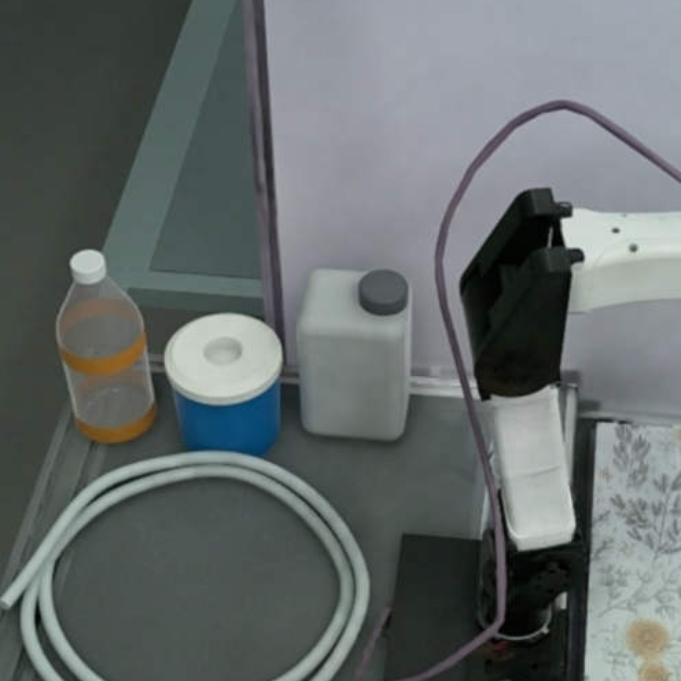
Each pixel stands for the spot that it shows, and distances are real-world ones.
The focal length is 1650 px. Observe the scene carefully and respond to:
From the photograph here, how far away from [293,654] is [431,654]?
0.410 ft

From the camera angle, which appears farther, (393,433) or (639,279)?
(393,433)

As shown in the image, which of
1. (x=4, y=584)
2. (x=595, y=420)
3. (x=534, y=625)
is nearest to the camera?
(x=534, y=625)

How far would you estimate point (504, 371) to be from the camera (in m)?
1.185

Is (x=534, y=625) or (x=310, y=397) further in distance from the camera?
(x=310, y=397)

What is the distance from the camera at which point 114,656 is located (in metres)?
1.479

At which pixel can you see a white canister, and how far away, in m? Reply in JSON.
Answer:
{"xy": [357, 350], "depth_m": 1.559}

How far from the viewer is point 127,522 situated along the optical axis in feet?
5.214

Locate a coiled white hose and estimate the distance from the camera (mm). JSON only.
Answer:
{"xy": [216, 466], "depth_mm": 1621}

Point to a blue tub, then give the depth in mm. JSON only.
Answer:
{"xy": [217, 427], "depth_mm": 1594}

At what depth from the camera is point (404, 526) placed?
1578 millimetres

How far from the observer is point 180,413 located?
5.303 ft

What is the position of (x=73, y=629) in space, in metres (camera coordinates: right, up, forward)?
(-0.243, -0.263, 1.502)

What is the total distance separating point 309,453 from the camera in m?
1.647

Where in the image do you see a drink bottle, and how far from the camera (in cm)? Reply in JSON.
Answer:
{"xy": [117, 326], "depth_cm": 156.4}

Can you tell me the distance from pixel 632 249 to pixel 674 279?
0.041m

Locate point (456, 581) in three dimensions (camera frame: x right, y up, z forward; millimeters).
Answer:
(106, -221, 1512)

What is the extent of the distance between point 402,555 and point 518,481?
259mm

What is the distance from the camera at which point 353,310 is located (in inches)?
61.19

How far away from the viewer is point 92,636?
58.89 inches

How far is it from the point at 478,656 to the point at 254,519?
0.887 ft
